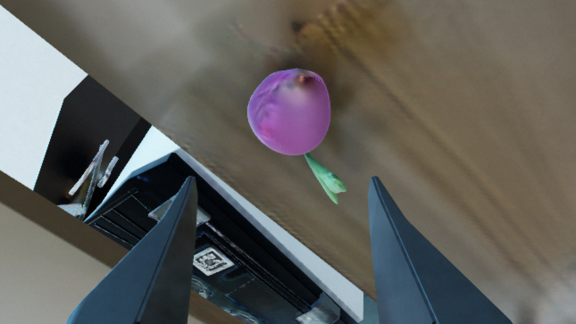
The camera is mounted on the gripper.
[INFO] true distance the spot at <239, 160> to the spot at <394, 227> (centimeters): 18.5
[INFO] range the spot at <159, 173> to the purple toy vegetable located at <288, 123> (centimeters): 36.3
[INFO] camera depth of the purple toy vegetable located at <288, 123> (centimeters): 22.1
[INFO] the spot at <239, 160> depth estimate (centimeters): 31.3
